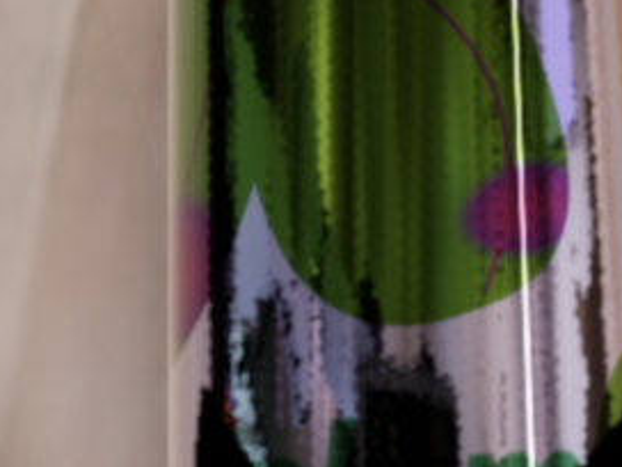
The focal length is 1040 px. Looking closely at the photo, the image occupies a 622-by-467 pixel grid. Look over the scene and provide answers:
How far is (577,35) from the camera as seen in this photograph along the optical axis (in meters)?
0.099

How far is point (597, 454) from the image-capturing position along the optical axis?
0.295ft

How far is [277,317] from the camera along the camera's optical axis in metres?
0.093

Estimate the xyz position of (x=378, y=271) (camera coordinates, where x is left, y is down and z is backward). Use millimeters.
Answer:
(-6, 3, -90)

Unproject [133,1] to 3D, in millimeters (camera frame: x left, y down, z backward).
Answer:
(25, -33, -156)

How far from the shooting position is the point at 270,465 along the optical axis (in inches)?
3.55

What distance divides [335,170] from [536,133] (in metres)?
0.019

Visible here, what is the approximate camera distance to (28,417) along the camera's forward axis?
14.4 cm

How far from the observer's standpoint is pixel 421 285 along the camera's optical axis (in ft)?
0.293

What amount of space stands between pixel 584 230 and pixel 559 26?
1.9cm

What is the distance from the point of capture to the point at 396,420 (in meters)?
0.087

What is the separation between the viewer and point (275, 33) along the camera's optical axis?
9.8cm

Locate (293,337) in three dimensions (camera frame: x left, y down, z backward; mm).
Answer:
(1, 9, -91)

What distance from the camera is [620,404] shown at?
9.3cm
